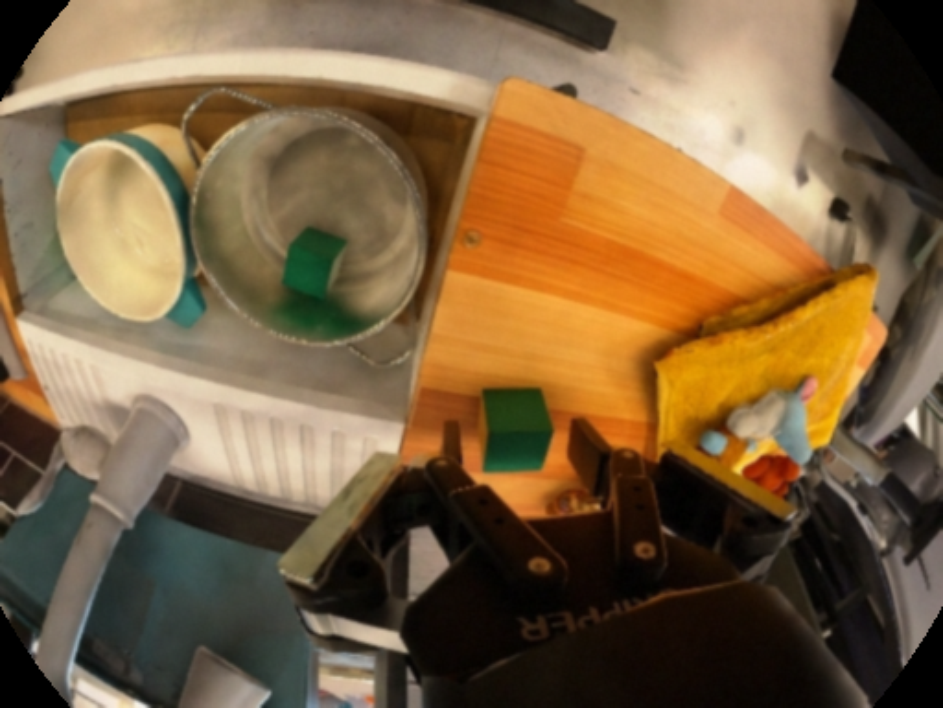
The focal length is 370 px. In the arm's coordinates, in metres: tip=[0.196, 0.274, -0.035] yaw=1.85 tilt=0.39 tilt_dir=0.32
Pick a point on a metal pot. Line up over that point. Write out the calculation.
Metal pot: at (255, 214)
Going straight down, the gripper lands at: (509, 408)
Gap right in the image ≈ -0.157 m
Gap up in the image ≈ 0.080 m
Image right, in the arm's axes = (cos(yaw), sin(yaw)) = (cos(1.85), sin(1.85)) = (-0.276, 0.961)
Image up, in the arm's axes = (-sin(yaw), cos(yaw)) = (-0.961, -0.276)
Move = gap right * image right + gap up * image up = -0.157 * (-0.276, 0.961) + 0.080 * (-0.961, -0.276) = (-0.034, -0.173) m
New position = tip + move = (0.196, 0.274) + (-0.034, -0.173) = (0.162, 0.101) m
Distance to move = sqrt((-0.034)^2 + (-0.173)^2) = 0.176 m
Lined up before moving (within 0.02 m)? 0.176 >= 0.02, so no
